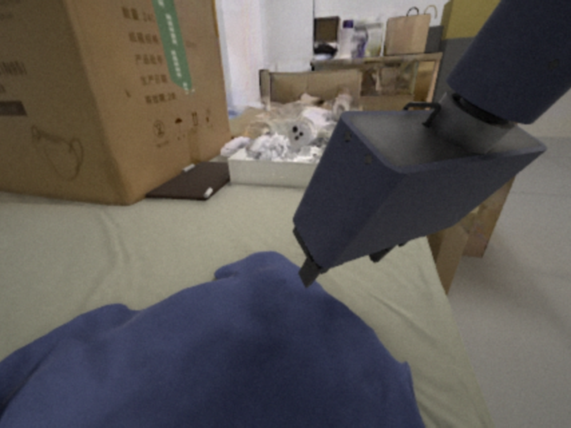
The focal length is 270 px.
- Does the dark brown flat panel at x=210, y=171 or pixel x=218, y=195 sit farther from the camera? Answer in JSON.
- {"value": "dark brown flat panel at x=210, y=171"}
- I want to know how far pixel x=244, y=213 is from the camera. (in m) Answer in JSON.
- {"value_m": 0.539}
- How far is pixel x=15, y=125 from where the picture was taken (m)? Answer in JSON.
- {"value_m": 0.572}
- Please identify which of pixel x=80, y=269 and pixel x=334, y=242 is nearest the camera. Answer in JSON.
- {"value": "pixel x=334, y=242"}
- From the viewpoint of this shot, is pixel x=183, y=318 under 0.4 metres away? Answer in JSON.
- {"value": true}
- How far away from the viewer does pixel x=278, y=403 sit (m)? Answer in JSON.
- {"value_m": 0.212}
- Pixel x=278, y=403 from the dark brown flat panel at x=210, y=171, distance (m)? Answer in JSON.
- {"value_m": 0.626}
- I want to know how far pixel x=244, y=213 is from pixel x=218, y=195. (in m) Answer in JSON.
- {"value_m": 0.119}
